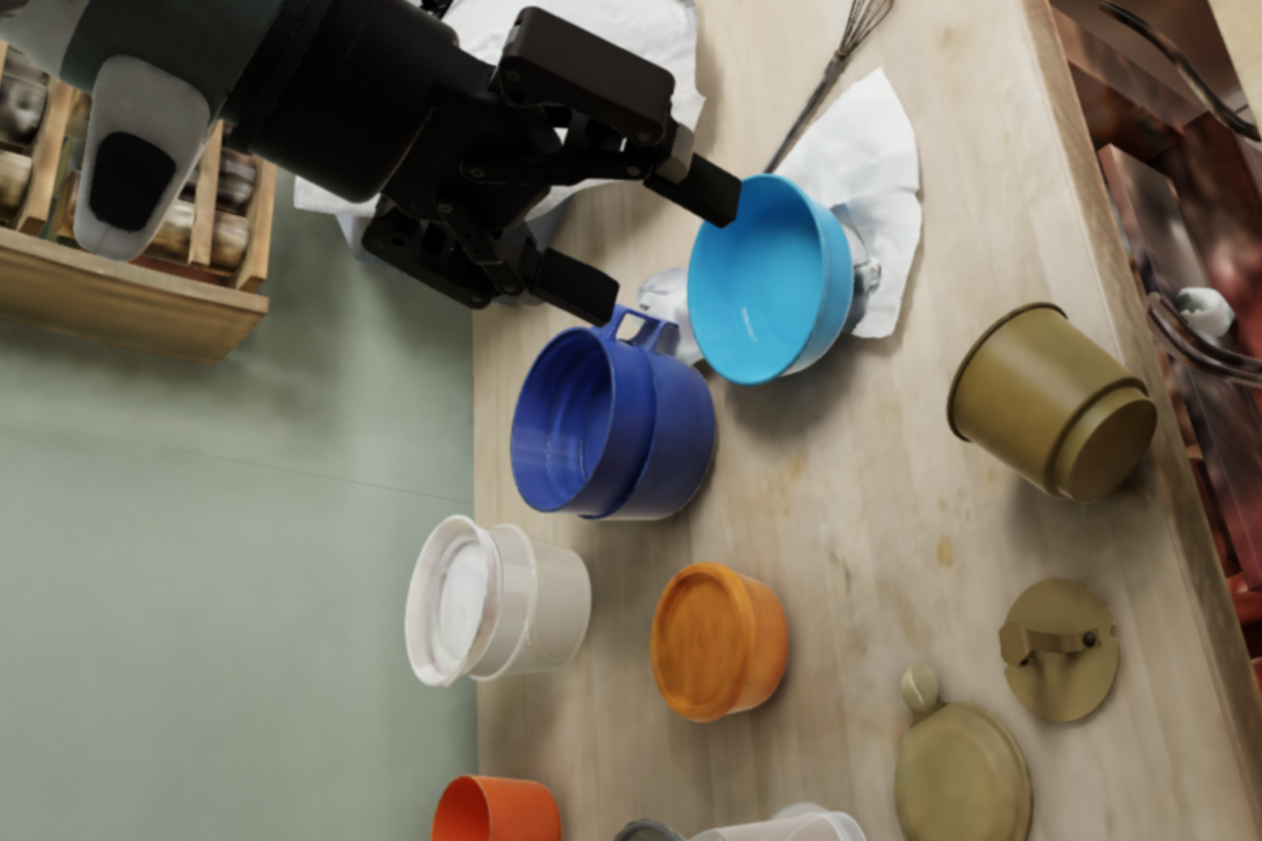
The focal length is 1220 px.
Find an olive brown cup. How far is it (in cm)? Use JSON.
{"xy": [1030, 411], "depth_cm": 48.0}
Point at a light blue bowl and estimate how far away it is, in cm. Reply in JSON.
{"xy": [773, 299], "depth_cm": 69.9}
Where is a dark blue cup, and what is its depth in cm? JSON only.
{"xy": [675, 387], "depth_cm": 70.4}
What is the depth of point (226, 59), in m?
0.38
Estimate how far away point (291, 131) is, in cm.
40.7
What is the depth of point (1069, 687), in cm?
50.3
